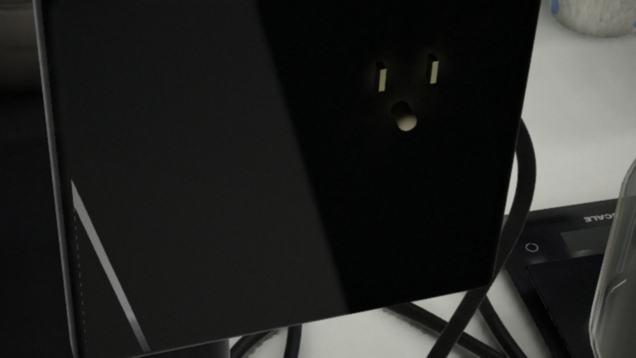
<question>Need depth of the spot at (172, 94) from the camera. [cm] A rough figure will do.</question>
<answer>30 cm.</answer>
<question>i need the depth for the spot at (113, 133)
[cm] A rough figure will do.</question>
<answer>30 cm.</answer>
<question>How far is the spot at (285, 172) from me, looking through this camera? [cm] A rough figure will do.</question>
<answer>33 cm.</answer>
